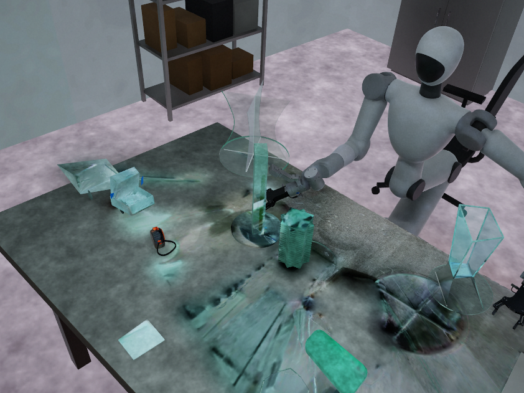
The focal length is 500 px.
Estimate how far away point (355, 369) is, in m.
1.427
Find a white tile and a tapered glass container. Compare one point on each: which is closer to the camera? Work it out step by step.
White tile: at (142, 344), depth ~ 159.4 cm
Tapered glass container: at (462, 281), depth ~ 185.8 cm
Compare the depths: 159.4 < 185.8
Closer: white tile
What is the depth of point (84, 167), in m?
2.059
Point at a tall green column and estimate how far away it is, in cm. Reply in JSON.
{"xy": [254, 221], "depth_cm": 193.1}
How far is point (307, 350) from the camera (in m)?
1.473
